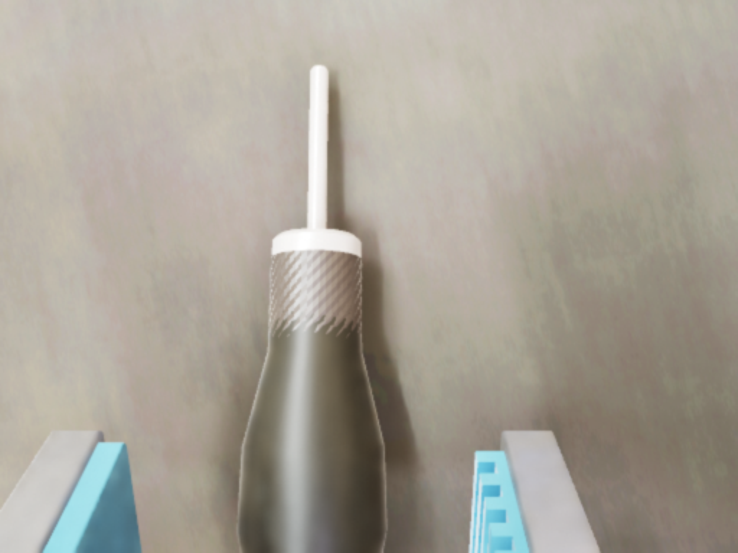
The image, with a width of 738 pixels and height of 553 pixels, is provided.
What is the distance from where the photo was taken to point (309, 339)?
0.12 m

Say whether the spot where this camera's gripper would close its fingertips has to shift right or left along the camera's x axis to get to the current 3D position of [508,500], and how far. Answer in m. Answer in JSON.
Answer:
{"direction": "right", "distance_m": 0.022}

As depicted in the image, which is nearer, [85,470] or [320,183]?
[85,470]

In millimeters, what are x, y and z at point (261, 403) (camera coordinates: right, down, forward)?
(-15, 18, 120)

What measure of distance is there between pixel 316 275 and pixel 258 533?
0.04 meters

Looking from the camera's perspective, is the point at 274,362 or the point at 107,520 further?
the point at 274,362

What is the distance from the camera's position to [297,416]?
11.6 centimetres

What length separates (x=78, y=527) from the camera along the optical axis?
0.269ft

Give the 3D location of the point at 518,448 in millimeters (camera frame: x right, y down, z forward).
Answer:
(17, 19, 93)

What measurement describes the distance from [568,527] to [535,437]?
1.5 cm

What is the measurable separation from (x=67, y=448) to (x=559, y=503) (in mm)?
54

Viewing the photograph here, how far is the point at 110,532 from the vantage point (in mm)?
90

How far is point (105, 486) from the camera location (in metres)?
0.09

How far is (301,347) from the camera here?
0.394 ft

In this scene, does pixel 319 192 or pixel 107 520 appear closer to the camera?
pixel 107 520

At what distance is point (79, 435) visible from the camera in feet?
0.31

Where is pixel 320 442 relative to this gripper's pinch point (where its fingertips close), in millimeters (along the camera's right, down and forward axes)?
(1, -6, 15)

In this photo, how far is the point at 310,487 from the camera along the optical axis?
11.3 cm

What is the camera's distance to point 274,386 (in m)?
0.12

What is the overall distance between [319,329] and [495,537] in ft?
0.15

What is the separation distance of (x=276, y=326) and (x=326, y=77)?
1.63 inches

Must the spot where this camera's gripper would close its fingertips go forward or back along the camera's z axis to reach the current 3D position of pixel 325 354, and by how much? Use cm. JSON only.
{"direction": "forward", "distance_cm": 2.0}

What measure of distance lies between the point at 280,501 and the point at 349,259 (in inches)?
1.43

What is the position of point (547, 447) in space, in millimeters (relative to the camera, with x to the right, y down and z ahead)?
(20, 19, 93)

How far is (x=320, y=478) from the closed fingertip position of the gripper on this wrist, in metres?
0.01
